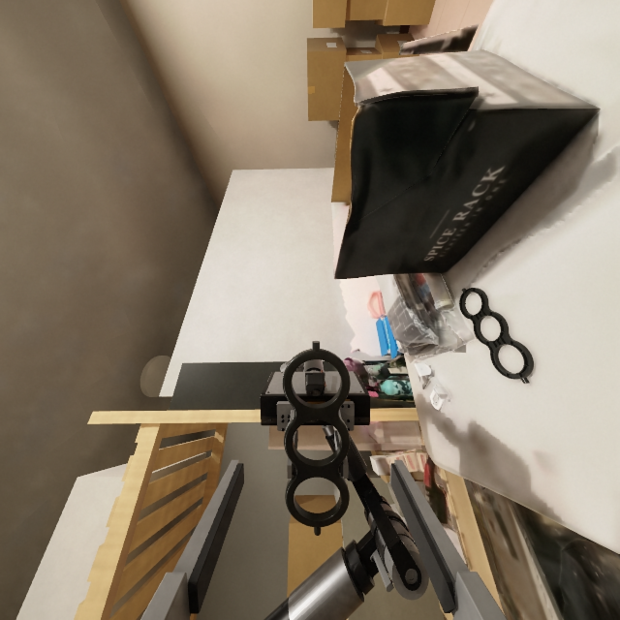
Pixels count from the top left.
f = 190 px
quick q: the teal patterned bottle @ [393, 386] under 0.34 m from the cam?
no
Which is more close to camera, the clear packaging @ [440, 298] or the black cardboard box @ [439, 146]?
the black cardboard box
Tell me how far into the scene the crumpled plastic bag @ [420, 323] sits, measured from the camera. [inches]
~16.9 in
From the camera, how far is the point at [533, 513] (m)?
~0.683 m
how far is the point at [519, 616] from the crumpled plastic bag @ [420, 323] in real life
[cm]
~113.7 cm
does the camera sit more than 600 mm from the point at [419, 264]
no
